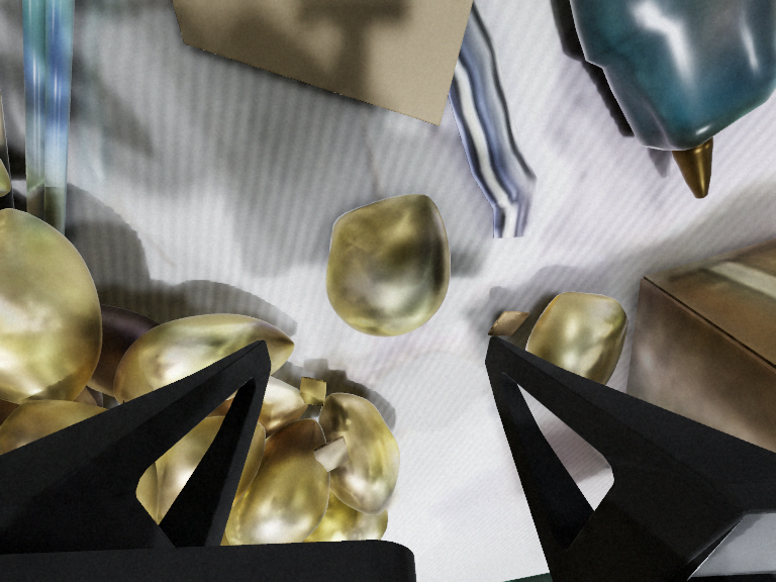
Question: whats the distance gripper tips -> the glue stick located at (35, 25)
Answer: Approximately 7.3in.

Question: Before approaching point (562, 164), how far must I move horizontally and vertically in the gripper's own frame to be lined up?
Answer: You'd move 3.8in right and 2.5in up.

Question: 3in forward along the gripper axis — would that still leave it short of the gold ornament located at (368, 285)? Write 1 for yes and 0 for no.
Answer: 0

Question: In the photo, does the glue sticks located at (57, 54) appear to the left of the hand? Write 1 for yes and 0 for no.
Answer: 1

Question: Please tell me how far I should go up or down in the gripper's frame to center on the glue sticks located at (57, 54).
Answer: Roughly 4.1in up.

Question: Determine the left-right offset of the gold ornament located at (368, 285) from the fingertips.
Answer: 0.2in left, roughly.

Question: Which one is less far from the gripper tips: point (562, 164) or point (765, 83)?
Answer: Nearer: point (562, 164)

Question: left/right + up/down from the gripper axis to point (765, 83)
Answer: It's 5.3in right and 3.6in up.

